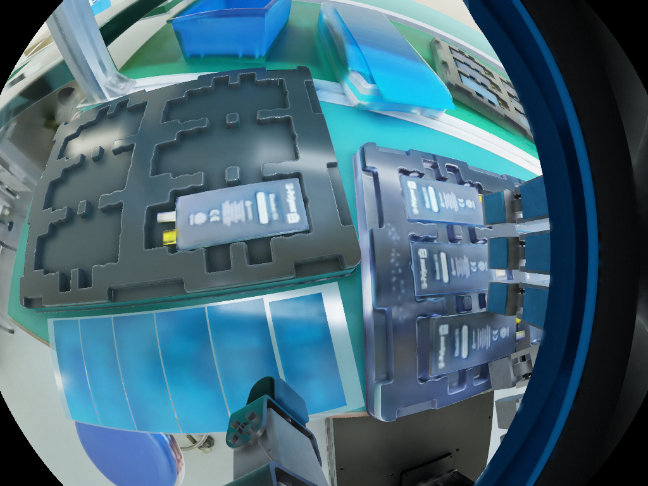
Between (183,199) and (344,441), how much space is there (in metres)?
0.595

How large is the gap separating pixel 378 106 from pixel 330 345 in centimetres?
24.5

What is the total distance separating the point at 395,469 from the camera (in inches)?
16.95

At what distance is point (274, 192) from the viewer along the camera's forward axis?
0.177 metres

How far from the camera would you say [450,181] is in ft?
0.726

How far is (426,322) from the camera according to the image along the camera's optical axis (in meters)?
0.174

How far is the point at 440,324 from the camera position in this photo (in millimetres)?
154

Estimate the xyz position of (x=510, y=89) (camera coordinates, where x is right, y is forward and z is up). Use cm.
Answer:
(44.5, 38.2, 36.5)

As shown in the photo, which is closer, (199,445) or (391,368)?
(391,368)

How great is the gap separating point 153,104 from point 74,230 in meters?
0.146

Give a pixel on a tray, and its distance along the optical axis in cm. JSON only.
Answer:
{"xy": [173, 138], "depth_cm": 17.3}

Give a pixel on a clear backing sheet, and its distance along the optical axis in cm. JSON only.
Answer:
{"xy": [334, 312], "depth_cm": 17.4}

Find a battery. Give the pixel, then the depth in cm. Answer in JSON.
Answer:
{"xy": [483, 339], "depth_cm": 15.5}

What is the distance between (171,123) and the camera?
6.98 inches

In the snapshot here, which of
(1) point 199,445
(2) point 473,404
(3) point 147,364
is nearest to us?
(3) point 147,364

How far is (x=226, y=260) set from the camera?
0.525 feet

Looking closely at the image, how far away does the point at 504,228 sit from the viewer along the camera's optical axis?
0.209 m

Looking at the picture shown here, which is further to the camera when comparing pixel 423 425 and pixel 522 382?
pixel 423 425

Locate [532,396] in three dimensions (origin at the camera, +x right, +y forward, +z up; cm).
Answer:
(1.7, 1.2, -1.2)

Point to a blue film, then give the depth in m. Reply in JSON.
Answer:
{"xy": [200, 386], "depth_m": 0.139}

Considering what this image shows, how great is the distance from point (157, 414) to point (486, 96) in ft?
2.009
